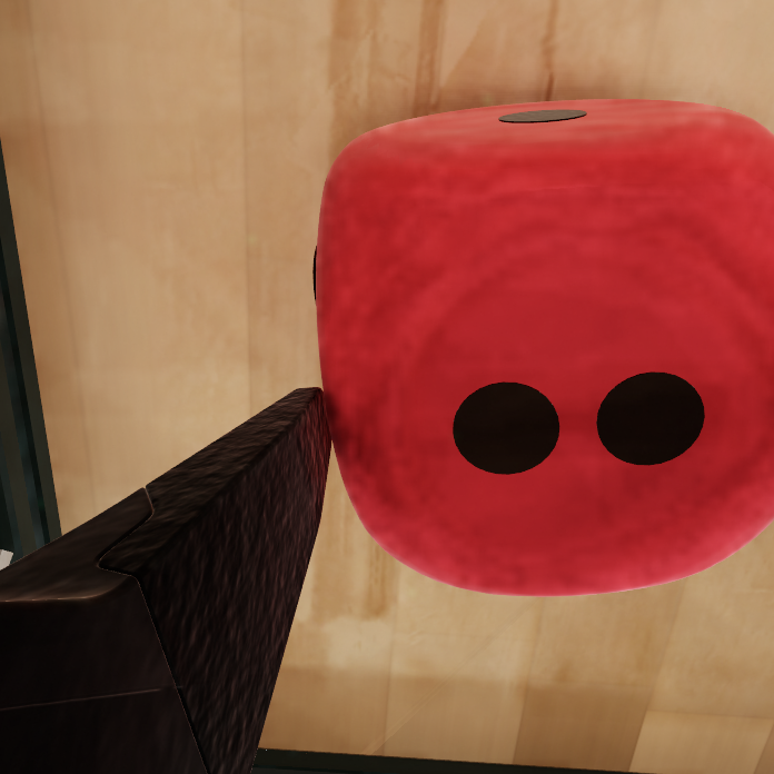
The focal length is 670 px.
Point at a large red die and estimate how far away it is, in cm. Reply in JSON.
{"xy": [586, 327], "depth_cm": 9.6}
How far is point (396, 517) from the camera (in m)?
0.11
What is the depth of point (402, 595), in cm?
22.1
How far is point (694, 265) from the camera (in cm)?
9.3
